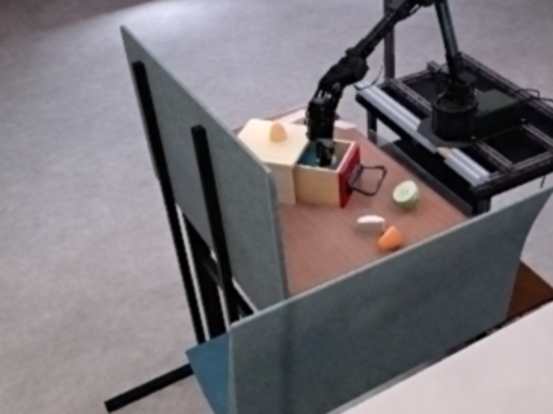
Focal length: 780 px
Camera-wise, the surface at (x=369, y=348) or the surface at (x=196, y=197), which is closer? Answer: surface at (x=369, y=348)
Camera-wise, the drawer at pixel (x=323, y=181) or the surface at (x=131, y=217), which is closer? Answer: drawer at pixel (x=323, y=181)
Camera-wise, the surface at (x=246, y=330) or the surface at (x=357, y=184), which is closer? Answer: surface at (x=246, y=330)
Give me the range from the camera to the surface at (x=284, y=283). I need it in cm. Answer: 130
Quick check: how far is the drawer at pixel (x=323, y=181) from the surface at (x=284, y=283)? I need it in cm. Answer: 30
